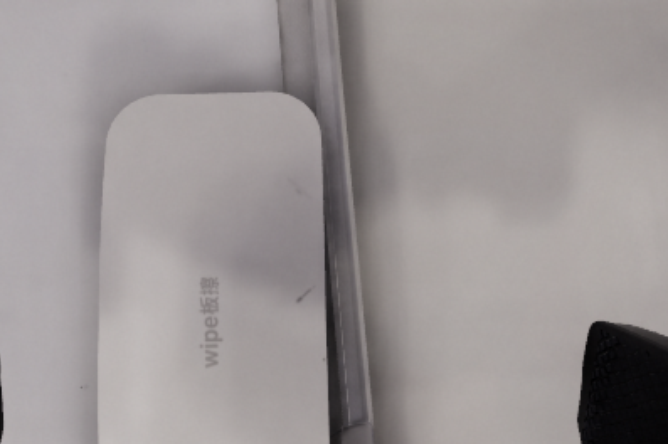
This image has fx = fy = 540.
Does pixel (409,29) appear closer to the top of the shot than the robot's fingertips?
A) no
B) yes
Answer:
B)
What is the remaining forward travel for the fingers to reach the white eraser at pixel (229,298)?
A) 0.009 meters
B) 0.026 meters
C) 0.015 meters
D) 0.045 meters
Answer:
D)
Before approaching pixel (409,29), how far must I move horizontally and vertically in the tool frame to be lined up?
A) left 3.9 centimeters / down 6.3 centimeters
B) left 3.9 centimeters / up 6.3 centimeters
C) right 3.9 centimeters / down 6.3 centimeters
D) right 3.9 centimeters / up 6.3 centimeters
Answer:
D)
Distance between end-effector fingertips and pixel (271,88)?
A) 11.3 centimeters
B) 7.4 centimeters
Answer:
A)
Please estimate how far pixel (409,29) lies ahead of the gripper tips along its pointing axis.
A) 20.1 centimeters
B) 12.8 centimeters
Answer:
B)
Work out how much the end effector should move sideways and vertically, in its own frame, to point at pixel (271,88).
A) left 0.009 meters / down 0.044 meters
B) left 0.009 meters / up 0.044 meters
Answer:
B)
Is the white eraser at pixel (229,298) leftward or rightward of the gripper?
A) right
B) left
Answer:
B)
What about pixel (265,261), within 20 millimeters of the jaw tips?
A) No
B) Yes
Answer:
A)
